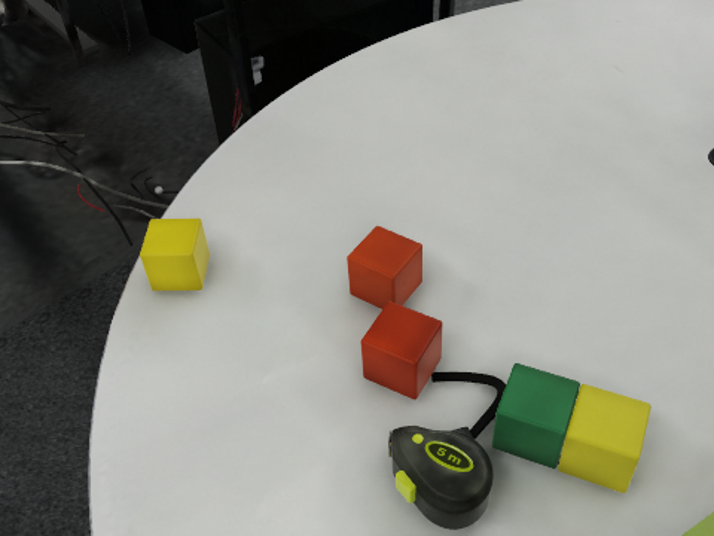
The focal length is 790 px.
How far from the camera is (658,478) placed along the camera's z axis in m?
0.59

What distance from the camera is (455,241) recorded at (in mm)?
769

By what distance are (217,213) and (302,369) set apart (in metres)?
0.23

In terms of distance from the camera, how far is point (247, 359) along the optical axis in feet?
2.23

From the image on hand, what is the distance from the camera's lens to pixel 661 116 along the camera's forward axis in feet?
2.93

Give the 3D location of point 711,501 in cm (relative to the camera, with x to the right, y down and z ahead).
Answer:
(25.3, 16.6, 57.3)

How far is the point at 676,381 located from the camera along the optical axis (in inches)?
25.40

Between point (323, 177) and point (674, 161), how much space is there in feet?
1.21

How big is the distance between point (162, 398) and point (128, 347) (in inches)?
2.71

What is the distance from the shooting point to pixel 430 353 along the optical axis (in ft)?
2.08

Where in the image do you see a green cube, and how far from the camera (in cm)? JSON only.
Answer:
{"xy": [527, 417], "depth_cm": 56.9}

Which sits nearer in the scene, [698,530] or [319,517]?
[698,530]

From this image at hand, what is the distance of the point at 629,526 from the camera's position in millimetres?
562

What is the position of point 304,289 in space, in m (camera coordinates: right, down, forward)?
(-0.050, 0.020, 0.734)

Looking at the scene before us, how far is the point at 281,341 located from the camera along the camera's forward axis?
2.269 ft

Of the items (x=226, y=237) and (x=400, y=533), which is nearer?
(x=400, y=533)

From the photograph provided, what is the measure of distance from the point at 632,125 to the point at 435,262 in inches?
12.08

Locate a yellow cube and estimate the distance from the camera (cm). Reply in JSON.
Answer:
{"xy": [604, 439], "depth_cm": 55.4}

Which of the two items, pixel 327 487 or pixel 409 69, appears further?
pixel 409 69

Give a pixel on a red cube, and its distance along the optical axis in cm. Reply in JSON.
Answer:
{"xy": [412, 353], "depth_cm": 61.3}
